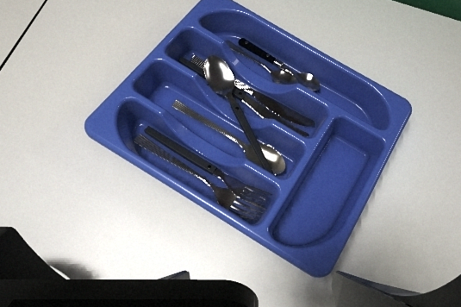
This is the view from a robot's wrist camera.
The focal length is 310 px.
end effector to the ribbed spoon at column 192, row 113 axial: 31.7 centimeters
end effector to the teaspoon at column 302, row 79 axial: 38.0 centimeters
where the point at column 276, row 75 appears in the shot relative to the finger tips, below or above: above
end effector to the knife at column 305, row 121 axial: 32.3 centimeters
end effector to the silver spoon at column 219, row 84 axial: 34.7 centimeters
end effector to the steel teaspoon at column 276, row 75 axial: 38.1 centimeters
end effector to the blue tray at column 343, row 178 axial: 26.2 centimeters
